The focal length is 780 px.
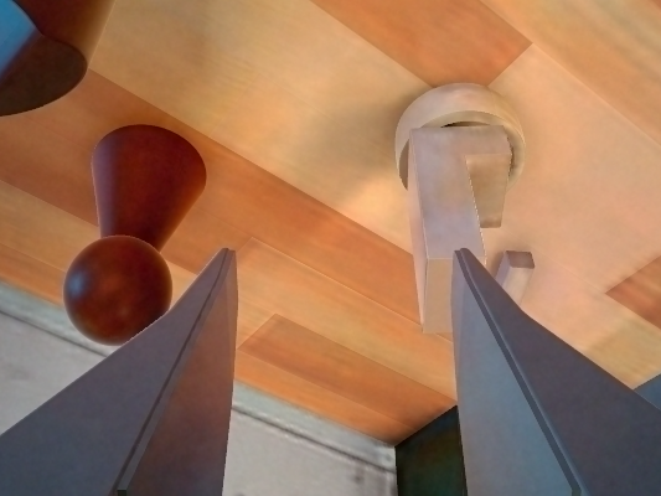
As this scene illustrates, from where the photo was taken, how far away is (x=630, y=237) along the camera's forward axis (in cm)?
29.5

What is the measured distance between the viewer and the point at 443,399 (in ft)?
1.206

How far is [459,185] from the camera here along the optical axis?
219 millimetres

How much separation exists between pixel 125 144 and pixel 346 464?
192 millimetres

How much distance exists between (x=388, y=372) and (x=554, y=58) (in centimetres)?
16.5

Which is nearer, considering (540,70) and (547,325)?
(540,70)

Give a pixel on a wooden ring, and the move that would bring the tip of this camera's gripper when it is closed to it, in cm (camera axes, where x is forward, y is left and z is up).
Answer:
(495,113), offset (8.6, -4.7, 4.6)

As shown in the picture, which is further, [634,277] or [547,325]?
[547,325]

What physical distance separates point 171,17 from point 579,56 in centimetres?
12.4

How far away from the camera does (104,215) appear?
243 mm

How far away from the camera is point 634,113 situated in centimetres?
25.6

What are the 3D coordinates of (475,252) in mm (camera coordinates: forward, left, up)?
(199, -37, -1)

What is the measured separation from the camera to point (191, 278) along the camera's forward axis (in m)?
0.309

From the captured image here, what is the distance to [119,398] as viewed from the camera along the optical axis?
10.0 centimetres

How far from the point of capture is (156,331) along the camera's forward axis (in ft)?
0.384

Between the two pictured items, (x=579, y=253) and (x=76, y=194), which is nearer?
(x=76, y=194)

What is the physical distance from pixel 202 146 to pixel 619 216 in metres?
0.153

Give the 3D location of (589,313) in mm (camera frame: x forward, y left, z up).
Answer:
(325, -108, -27)

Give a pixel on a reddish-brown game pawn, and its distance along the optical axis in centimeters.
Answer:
[168, 170], 25.2 centimeters
